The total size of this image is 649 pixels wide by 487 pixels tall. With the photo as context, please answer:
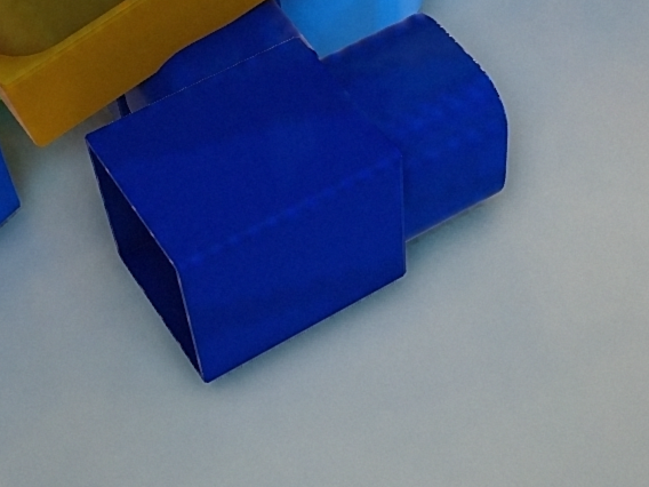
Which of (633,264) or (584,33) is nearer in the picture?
(633,264)

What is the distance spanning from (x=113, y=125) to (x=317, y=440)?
57mm

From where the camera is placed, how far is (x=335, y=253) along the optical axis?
0.221 meters

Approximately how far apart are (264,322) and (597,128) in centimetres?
7.3

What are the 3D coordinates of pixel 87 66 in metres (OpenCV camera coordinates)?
(-0.036, -0.027, 0.219)

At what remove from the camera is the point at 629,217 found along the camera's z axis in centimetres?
24.2

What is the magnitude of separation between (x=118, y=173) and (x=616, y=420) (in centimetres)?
8.3

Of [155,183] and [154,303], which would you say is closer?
[155,183]

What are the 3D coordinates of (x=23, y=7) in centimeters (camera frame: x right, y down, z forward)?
(-4.2, -3.3, 20.3)

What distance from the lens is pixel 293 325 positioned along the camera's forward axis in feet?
0.748

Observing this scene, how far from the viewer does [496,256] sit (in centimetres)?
23.9

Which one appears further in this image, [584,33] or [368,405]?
[584,33]

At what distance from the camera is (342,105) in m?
0.219

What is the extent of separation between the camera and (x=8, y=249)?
24.7cm

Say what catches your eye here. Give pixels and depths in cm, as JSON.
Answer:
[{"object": "dark blue block", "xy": [295, 216], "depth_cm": 20.9}]

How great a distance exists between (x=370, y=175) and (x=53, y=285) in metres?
0.062

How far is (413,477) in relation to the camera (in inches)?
8.49

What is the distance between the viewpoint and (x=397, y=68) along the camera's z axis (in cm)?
22.5
